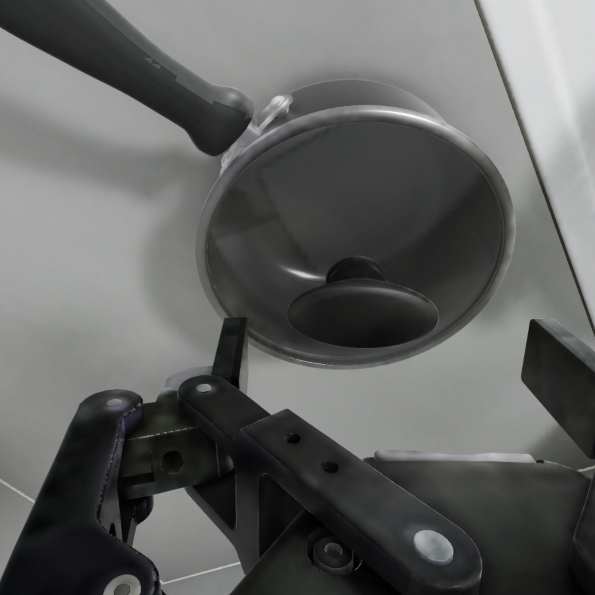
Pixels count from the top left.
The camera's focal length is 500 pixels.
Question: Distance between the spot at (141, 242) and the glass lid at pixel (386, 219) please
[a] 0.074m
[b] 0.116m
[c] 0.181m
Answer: [c]

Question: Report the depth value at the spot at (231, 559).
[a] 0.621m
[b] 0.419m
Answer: [a]

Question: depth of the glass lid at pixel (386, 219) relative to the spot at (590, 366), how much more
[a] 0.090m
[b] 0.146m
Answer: [a]

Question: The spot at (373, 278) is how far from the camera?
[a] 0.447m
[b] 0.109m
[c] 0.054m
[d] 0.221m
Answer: [d]

